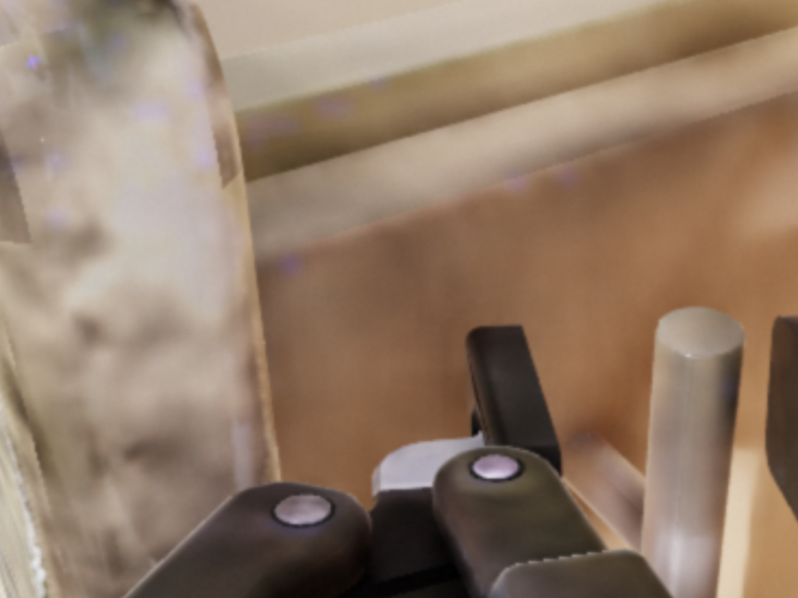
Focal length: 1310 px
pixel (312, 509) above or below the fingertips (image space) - Below.
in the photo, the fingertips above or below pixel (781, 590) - Above.
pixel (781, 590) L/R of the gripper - Right.
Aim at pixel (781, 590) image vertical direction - Down.
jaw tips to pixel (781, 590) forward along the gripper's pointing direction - 58 mm.
